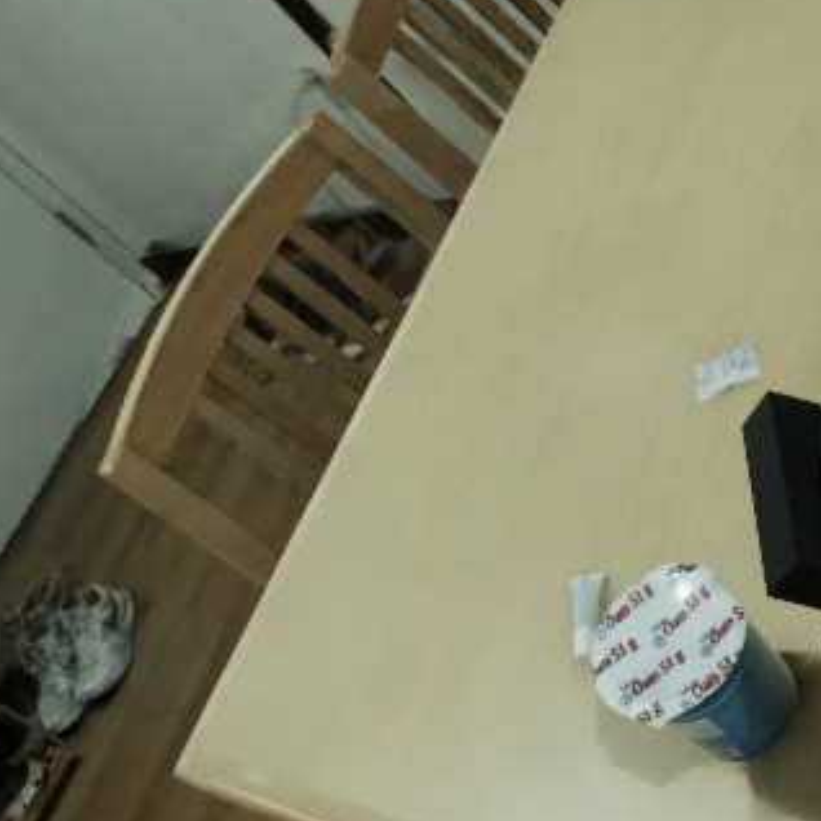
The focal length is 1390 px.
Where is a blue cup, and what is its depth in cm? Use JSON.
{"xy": [669, 633], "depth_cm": 79.2}
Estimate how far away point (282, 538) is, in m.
2.605
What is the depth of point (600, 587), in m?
0.949
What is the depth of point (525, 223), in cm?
129.5
